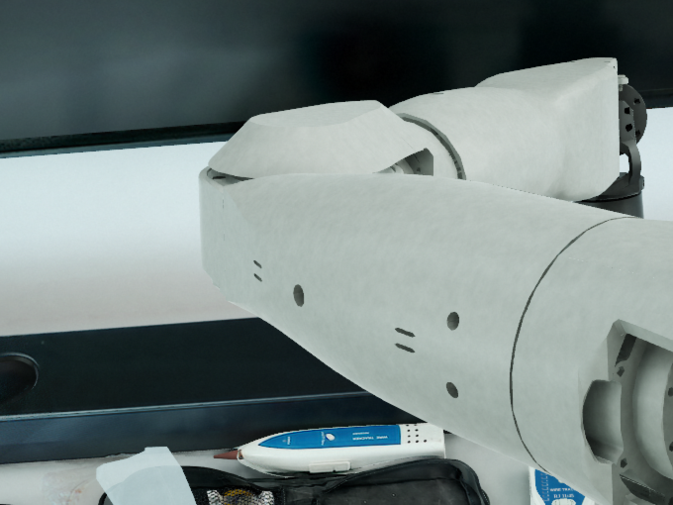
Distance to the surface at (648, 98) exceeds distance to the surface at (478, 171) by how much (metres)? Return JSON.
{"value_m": 0.40}
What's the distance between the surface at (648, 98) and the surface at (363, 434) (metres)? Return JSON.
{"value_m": 0.39}
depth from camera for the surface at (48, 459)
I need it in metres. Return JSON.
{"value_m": 1.34}
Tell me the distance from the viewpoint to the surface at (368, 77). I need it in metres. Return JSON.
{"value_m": 1.34}
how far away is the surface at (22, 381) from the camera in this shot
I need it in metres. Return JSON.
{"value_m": 1.36}
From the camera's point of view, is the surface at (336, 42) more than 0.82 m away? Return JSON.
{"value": true}
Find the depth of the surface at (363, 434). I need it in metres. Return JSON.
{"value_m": 1.30}
